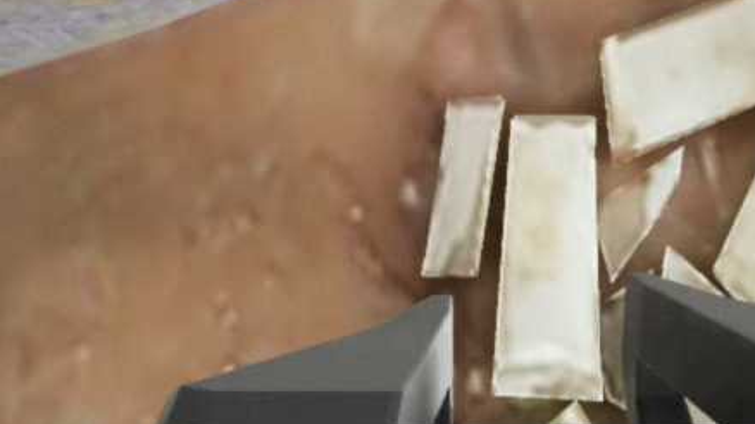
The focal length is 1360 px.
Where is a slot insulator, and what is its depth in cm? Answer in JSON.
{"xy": [547, 312], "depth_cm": 19.5}
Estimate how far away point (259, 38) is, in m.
0.207
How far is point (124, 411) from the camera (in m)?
0.200
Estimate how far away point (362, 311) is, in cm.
20.0
